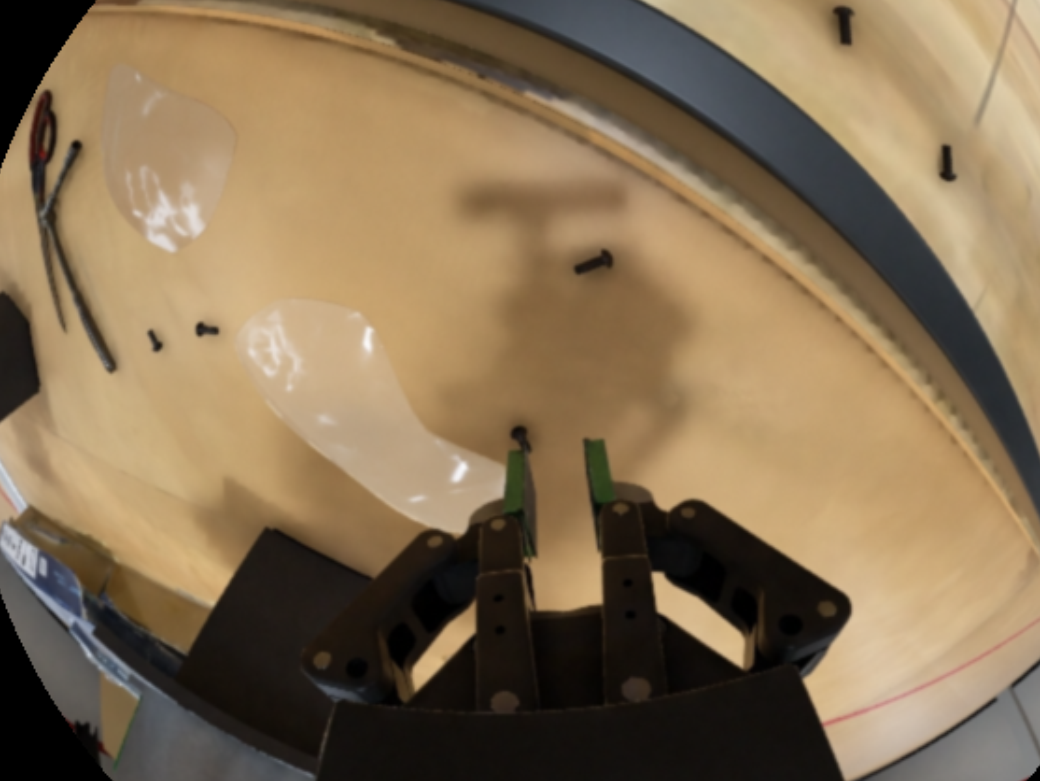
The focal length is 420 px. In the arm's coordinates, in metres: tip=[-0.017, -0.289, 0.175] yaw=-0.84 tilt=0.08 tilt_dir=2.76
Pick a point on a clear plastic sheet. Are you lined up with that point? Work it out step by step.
Clear plastic sheet: pixel (144, 169)
Where the gripper would land: (562, 375)
Gap right in the image ~ -0.266 m
Gap up in the image ~ 0.189 m
Image right, in the arm's axes = (cos(yaw), sin(yaw)) = (cos(-0.84), sin(-0.84)) = (0.667, -0.745)
Image up, in the arm's axes = (-sin(yaw), cos(yaw)) = (0.745, 0.667)
Move = gap right * image right + gap up * image up = -0.266 * (0.667, -0.745) + 0.189 * (0.745, 0.667) = (-0.037, 0.324) m
New position = tip + move = (-0.017, -0.289) + (-0.037, 0.324) = (-0.054, 0.035) m
Distance to move = sqrt((-0.037)**2 + 0.324**2) = 0.326 m
Lined up (within 0.02 m)? 0.326 >= 0.02, so no
